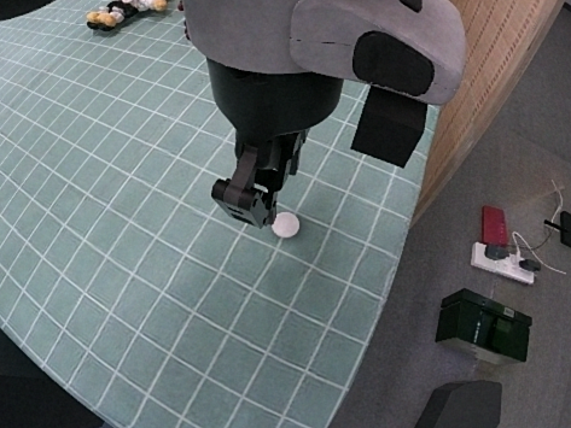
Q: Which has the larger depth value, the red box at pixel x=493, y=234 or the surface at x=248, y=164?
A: the red box at pixel x=493, y=234
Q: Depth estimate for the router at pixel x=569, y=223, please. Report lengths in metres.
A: 1.166 meters
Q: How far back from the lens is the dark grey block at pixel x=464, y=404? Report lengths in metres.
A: 0.788 meters
